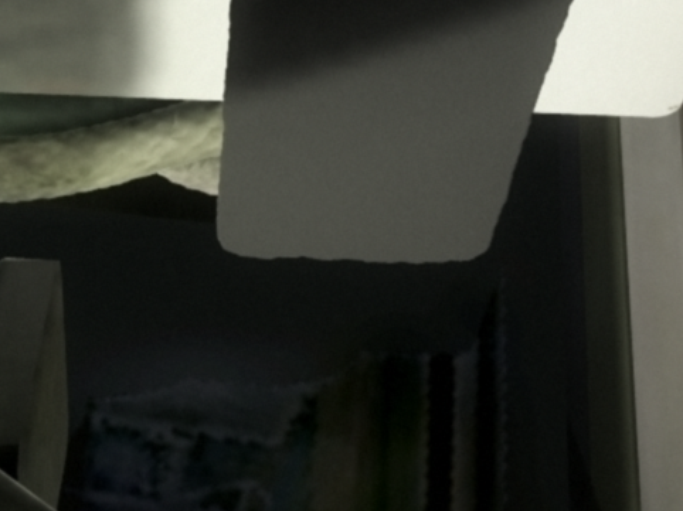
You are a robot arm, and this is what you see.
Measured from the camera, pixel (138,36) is 41.8 centimeters away.
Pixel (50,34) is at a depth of 41.7 centimeters.
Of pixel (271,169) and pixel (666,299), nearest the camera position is pixel (271,169).
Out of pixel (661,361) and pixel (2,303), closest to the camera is pixel (2,303).
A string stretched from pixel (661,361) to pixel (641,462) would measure 7.8 centimeters.
